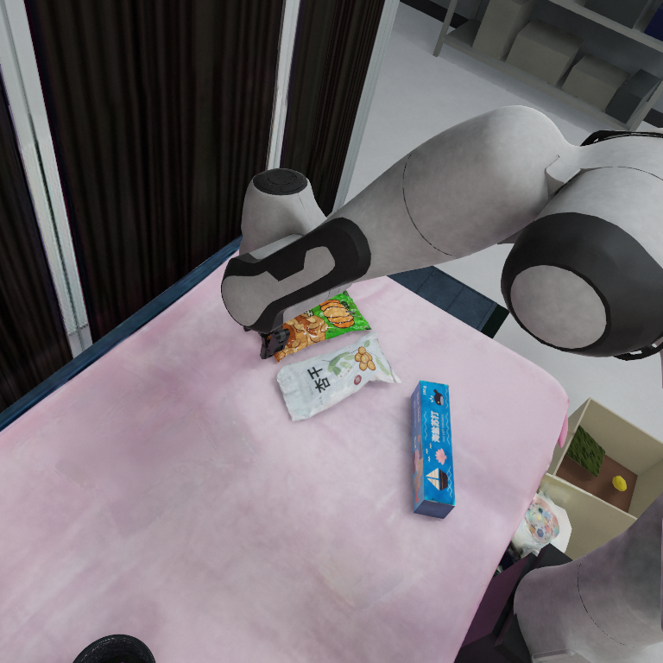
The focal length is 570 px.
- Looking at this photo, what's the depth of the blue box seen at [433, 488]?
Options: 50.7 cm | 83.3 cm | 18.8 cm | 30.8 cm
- 83.3 cm
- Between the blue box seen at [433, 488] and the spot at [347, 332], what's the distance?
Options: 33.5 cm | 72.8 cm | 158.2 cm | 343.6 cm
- 33.5 cm
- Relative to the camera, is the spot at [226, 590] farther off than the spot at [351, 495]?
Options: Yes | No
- No
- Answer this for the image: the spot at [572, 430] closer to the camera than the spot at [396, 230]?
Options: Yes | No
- No
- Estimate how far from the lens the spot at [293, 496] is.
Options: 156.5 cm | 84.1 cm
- 84.1 cm
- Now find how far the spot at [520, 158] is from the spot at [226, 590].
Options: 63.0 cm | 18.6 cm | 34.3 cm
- 63.0 cm
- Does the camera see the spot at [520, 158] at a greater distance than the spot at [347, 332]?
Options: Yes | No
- No
